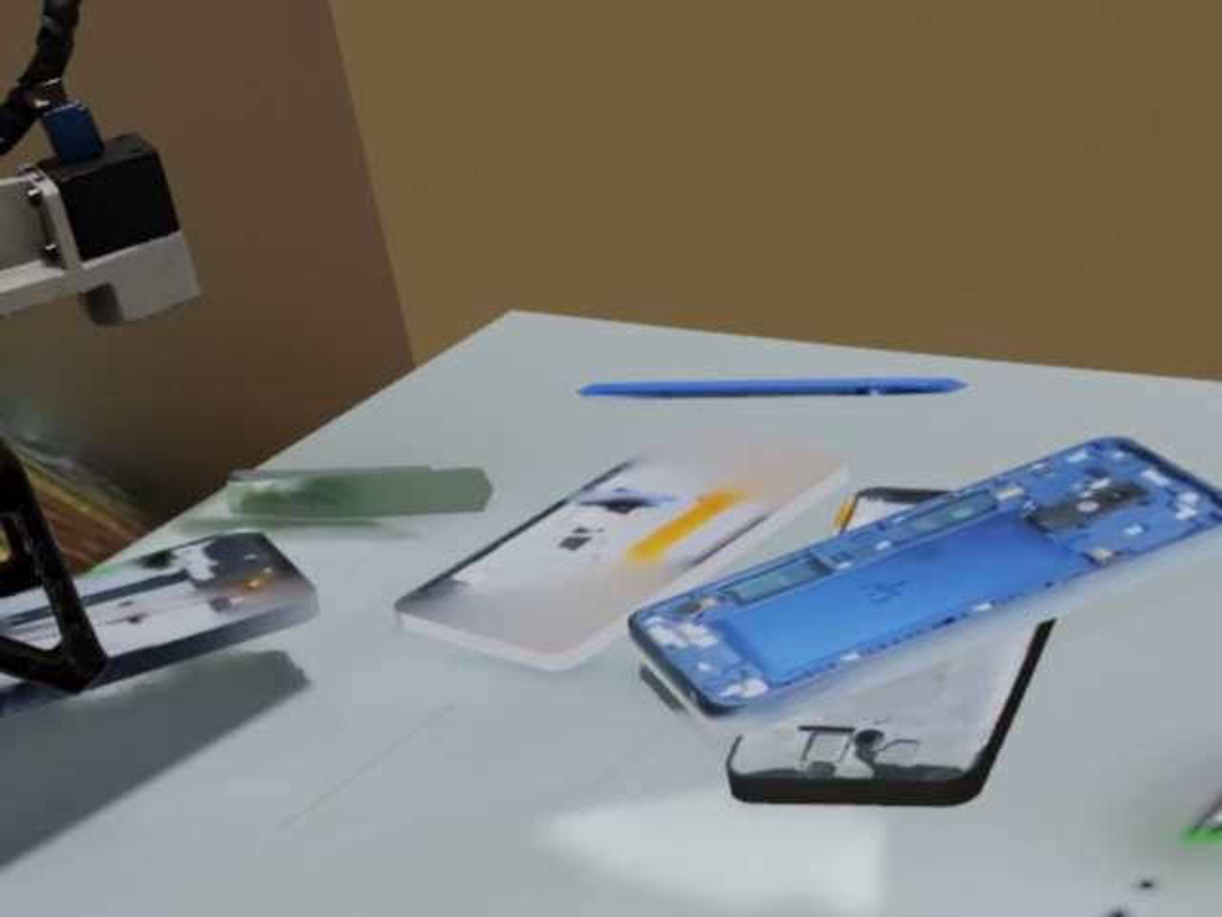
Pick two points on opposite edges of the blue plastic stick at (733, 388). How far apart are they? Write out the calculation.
Actual size ≈ 15.1 cm
Opposite edges: (578, 391), (969, 384)
Apparent size = √((969 − 578)² + (391 − 384)²) = 391 px
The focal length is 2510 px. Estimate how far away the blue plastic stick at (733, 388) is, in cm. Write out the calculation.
Depth = focal length × actual size / apparent size = 2510 × 15.1 / 391 = 96.9 cm
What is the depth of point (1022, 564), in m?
0.720
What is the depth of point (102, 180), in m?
0.683
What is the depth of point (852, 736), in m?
0.667
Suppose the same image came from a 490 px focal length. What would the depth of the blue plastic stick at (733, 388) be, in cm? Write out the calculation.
Depth = focal length × actual size / apparent size = 490 × 15.1 / 391 = 18.9 cm
